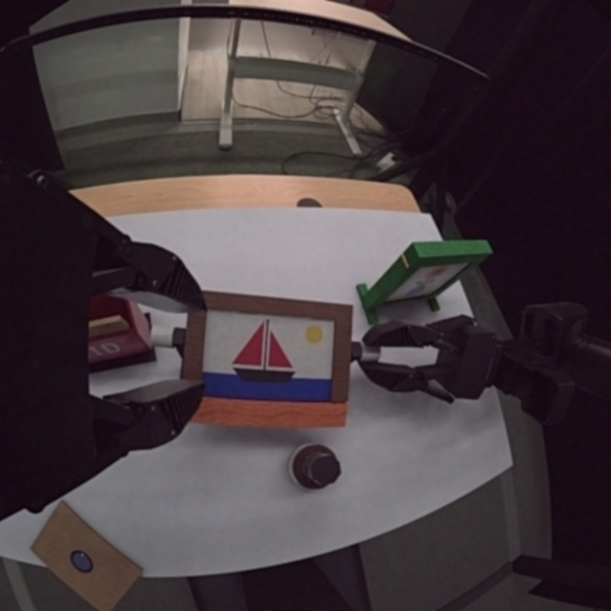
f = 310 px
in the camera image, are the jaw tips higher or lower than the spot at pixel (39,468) In the camera image, the jaw tips appear higher than the spot at pixel (39,468).
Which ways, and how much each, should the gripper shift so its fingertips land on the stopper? Go 81 mm right, 121 mm down and 117 mm forward.
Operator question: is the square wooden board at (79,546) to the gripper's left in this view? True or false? True.
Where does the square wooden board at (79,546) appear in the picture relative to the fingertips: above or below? The square wooden board at (79,546) appears below the fingertips in the picture.
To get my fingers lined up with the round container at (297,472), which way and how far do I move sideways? Best guess: 46 mm right.
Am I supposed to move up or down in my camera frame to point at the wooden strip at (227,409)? Down.
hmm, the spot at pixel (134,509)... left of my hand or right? Hmm, left.
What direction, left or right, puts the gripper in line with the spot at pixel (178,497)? Left, that's it.
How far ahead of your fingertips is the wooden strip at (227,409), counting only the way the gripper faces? Approx. 86 mm.
